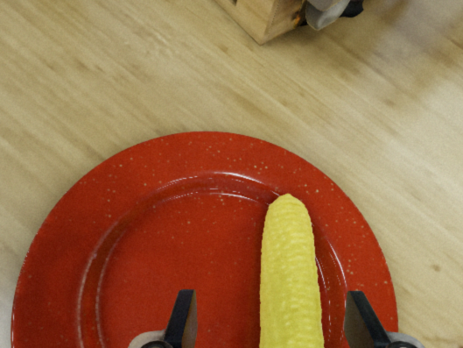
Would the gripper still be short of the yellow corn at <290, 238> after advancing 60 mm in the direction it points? yes
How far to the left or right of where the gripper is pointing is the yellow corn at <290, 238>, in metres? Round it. right by 0.02
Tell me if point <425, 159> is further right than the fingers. yes
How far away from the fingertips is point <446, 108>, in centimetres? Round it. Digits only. 35
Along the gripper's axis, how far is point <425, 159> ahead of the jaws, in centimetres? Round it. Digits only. 22
